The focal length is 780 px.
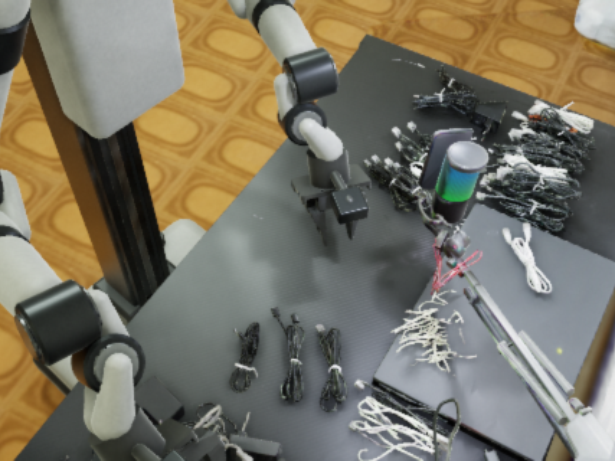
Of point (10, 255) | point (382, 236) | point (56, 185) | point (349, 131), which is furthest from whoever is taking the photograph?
point (56, 185)

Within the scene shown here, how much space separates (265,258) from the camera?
1205 millimetres

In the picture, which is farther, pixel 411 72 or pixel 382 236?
pixel 411 72

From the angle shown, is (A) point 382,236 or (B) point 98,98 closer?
(B) point 98,98

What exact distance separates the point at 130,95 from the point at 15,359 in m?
1.062

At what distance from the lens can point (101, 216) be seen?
141.0 cm

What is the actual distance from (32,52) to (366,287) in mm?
598

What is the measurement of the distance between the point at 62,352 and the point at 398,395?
493 mm

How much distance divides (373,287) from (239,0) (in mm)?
470

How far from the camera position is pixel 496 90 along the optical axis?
143.2 cm

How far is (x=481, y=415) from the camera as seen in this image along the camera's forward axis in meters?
1.027

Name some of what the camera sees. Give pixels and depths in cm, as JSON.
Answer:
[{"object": "black tied cable", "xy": [401, 179], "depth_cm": 128.2}, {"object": "black power adapter", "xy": [486, 115], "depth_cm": 135.0}, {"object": "white coiled cable", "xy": [386, 409], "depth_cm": 102.2}, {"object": "white tied cable", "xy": [536, 284], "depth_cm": 112.9}]

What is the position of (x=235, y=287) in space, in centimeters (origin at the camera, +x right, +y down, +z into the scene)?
(-10.8, 8.5, 117.4)

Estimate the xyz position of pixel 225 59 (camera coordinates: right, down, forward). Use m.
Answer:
(-0.266, -0.553, 2.536)

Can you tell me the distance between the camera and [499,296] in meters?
1.141

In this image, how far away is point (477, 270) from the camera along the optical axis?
1.168m

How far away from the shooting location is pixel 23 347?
1912 millimetres

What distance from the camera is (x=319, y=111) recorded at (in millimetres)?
1027
